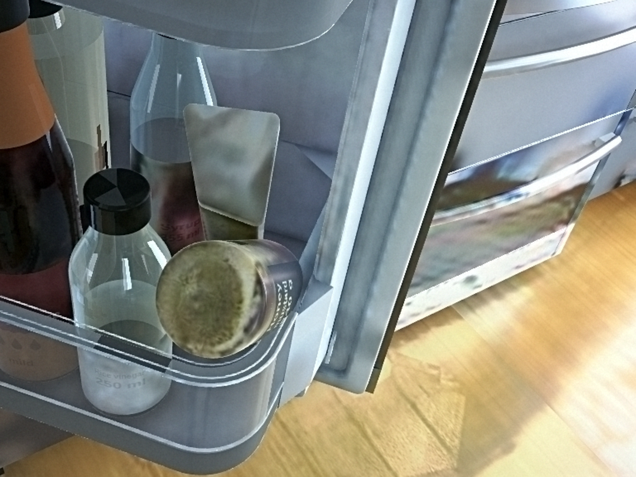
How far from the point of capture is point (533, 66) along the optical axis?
1.19 metres

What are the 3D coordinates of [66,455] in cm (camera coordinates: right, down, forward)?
(-47.2, 40.8, 139.0)

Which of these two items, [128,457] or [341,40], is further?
[128,457]

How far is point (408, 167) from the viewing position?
1.315 feet

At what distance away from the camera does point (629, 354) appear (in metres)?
1.78

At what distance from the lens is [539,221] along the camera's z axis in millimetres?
1761

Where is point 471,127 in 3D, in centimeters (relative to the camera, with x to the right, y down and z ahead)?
(27.5, -19.8, 132.4)

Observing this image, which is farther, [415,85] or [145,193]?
[415,85]

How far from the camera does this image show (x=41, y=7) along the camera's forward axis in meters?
0.37

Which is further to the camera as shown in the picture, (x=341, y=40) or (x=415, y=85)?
(x=341, y=40)

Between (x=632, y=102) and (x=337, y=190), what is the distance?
145.9 centimetres

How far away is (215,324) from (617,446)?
1469mm

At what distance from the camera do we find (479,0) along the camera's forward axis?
0.33 m

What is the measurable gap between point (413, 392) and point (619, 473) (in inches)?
17.78

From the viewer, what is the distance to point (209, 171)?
15.99 inches

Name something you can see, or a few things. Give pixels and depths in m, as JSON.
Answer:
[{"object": "container", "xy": [240, 160], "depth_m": 0.409}]

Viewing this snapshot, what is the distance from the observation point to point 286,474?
142.8cm

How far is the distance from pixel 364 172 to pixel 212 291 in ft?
0.33
